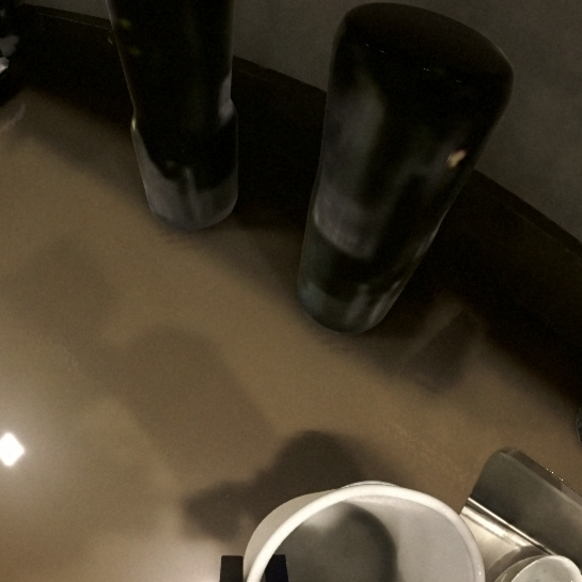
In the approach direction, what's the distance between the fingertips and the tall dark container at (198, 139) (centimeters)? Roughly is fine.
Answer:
Roughly 21 cm
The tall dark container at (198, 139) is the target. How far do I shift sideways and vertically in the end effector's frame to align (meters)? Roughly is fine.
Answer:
Left: 0.04 m / up: 0.22 m
